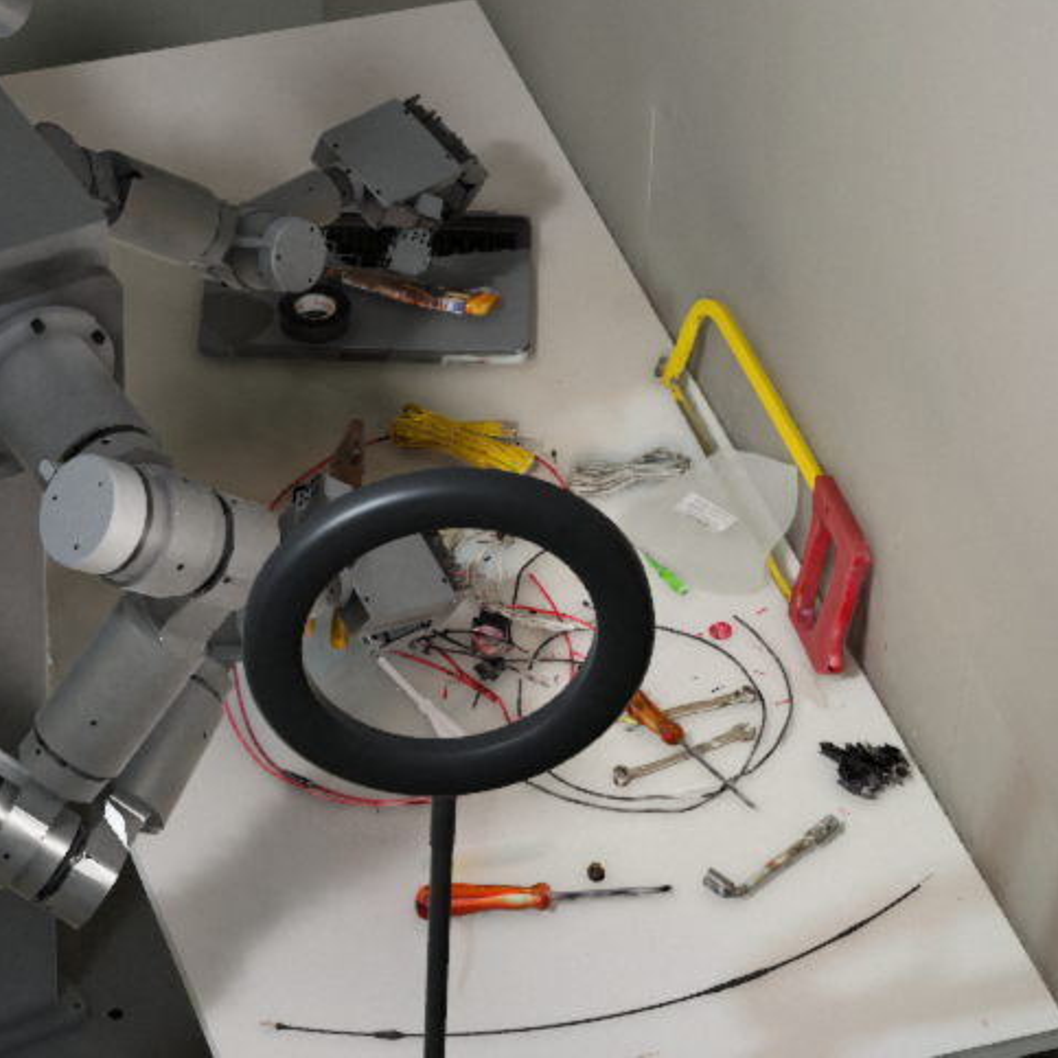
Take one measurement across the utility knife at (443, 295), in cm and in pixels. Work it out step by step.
Actual span ≈ 15.1 cm
Edges: (342, 280), (499, 304)
Span in the image = √((499 − 342)² + (304 − 280)²) = 159 px
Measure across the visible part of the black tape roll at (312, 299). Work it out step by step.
Actual span ≈ 6.6 cm
Edges: (278, 314), (350, 314)
Span in the image = 350 − 278 = 72 px
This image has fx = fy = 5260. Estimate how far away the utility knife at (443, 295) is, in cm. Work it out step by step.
Depth = focal length × actual span / span in the image = 5260 × 15.1 / 159 = 499.5 cm
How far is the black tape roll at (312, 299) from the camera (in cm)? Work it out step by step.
Depth = focal length × actual span / span in the image = 5260 × 6.6 / 72 = 482.2 cm
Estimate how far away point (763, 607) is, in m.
4.619
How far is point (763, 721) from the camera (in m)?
4.495
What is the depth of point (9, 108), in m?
4.110
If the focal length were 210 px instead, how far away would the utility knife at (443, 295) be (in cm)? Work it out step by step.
Depth = focal length × actual span / span in the image = 210 × 15.1 / 159 = 19.9 cm
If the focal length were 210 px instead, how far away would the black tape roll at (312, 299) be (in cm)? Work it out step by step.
Depth = focal length × actual span / span in the image = 210 × 6.6 / 72 = 19.2 cm
